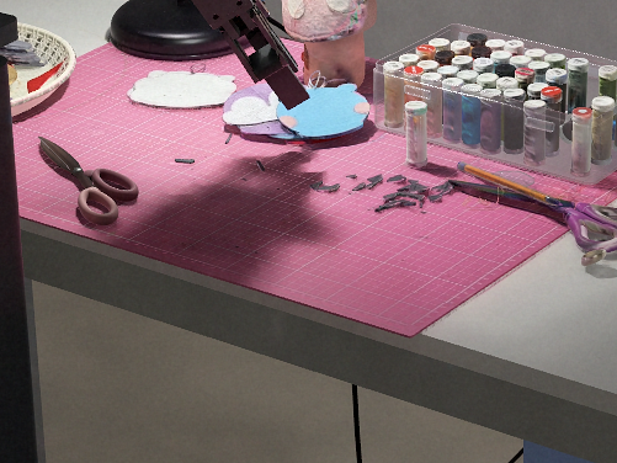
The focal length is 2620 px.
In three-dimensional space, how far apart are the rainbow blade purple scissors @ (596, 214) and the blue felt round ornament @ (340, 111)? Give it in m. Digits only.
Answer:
0.30
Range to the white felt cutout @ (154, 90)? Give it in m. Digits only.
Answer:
2.45
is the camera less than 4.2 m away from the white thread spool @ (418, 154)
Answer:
Yes
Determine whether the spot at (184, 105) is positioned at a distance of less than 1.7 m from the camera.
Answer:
No
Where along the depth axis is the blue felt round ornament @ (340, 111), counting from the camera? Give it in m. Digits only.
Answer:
2.36
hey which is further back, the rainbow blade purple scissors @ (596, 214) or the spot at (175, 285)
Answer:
spot at (175, 285)
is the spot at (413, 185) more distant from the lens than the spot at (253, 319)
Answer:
No
